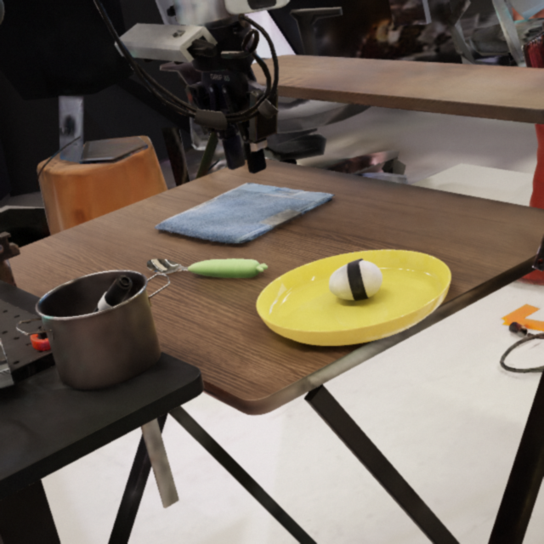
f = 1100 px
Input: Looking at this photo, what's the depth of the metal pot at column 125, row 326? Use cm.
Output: ~90.1 centimetres.
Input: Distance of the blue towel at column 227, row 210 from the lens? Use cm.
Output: ~137.7 centimetres.
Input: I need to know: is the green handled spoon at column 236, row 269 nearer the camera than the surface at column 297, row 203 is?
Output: Yes.
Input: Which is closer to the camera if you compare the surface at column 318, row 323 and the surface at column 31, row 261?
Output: The surface at column 318, row 323.
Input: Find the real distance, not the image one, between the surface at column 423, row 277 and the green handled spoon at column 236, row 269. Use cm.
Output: ~21.0 centimetres.
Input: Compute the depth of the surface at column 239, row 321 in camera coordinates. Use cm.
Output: ~106.5 centimetres.
